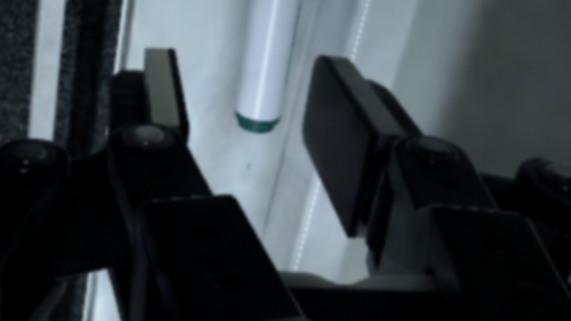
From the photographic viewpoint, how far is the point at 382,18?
24.3 centimetres

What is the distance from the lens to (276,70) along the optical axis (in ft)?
0.80

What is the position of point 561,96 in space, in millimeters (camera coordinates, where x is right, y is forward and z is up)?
(188, 543, 48)

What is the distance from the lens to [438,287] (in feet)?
0.31

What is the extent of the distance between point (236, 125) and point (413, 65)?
42.1cm

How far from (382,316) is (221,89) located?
0.18m

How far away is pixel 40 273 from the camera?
0.11 meters

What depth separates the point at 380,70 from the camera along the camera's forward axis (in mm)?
254

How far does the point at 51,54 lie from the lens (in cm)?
68.3

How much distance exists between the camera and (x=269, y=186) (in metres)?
0.29

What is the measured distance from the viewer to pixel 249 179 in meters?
0.29

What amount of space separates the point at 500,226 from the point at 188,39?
16.2 cm

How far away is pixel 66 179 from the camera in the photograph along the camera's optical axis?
10.2 centimetres

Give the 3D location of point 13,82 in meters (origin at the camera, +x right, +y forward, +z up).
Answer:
(-0.362, 0.895, 0.102)

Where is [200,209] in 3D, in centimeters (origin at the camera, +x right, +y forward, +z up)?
(-1.1, 8.8, -0.6)
